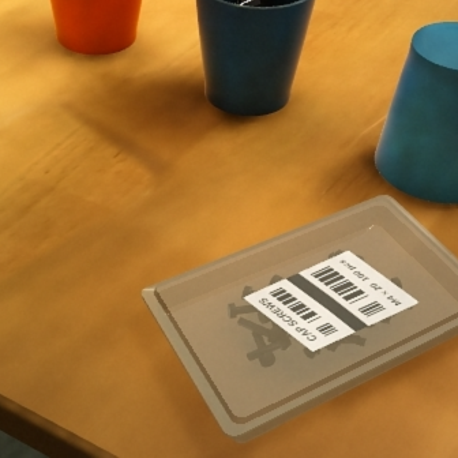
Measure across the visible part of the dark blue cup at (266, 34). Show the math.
True size ≈ 6.7 cm
Opposite edges: (199, 34), (306, 34)
Size in the image = 306 − 199 = 107 px
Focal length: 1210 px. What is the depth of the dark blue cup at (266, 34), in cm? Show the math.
Depth = focal length × true size ÷ size in the image = 1210 × 6.7 ÷ 107 = 75.8 cm
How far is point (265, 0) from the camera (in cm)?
76.4
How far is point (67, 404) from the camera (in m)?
0.572
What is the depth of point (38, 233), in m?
0.677
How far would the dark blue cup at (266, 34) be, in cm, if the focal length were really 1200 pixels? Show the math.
Depth = focal length × true size ÷ size in the image = 1200 × 6.7 ÷ 107 = 75.1 cm
